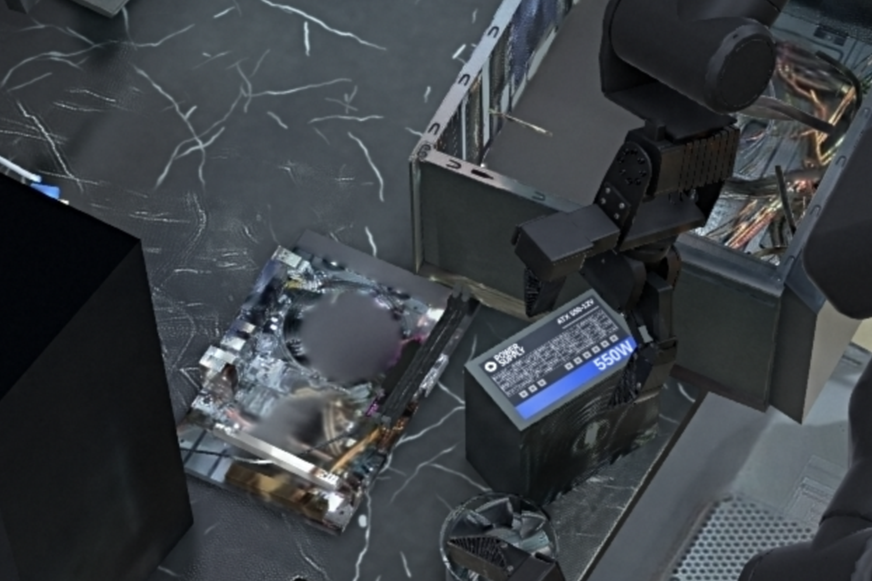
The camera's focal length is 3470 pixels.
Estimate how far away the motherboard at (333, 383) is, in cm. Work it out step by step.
True size ~ 17.9 cm
Endpoints: (232, 323), (406, 427)
Size in pixels = sqrt((406 - 232)**2 + (427 - 323)**2) = 203 px
Depth = focal length * true size / size in pixels = 3470 * 17.9 / 203 = 306.0 cm
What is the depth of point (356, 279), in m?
3.057
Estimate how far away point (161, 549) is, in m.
2.914
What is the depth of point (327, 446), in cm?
297.2
